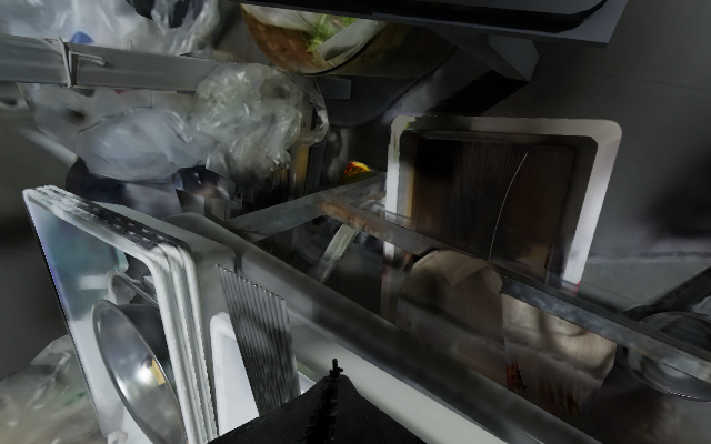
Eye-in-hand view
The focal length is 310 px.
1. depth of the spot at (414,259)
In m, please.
0.711
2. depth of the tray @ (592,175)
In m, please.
0.440
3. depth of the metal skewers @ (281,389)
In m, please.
0.182
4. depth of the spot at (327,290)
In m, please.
0.257
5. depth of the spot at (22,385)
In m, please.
0.384
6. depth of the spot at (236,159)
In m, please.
0.535
